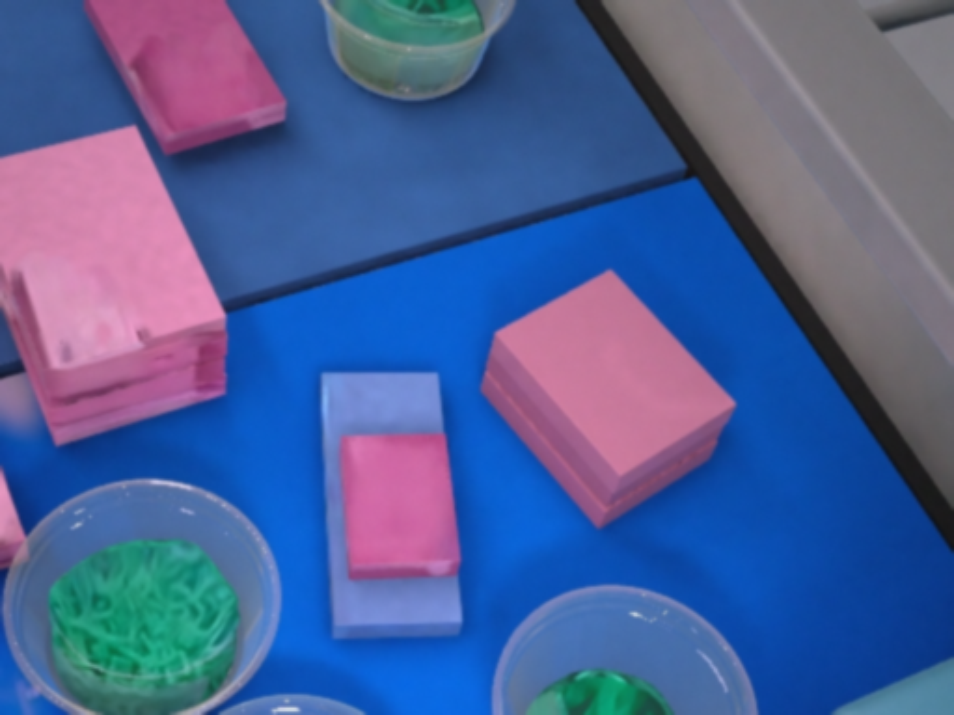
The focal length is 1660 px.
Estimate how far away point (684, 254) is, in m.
1.100
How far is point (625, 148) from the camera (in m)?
1.147
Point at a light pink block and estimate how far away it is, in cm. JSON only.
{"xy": [73, 246], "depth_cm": 93.0}
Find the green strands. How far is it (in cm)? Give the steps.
Position in the image: (205, 606)
Edge pixels: (175, 562), (236, 640)
Span in the image = √((236 − 175)² + (640 − 562)²) = 99 px
Physical span ≈ 5.3 cm
Distance = focal length × physical span / span in the image = 1660 × 5.3 / 99 = 88.9 cm
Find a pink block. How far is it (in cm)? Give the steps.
Position in the image: (392, 498)
Edge pixels: (393, 433), (405, 576)
Span in the image = √((405 − 393)² + (576 − 433)²) = 144 px
Physical span ≈ 8.4 cm
Distance = focal length × physical span / span in the image = 1660 × 8.4 / 144 = 96.8 cm
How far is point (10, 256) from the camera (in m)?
0.920
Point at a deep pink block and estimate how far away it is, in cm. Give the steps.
Position in the image: (202, 47)
Edge pixels: (129, 91), (242, 28)
Span in the image = √((242 − 129)² + (91 − 28)²) = 129 px
Physical span ≈ 8.9 cm
Distance = focal length × physical span / span in the image = 1660 × 8.9 / 129 = 114.5 cm
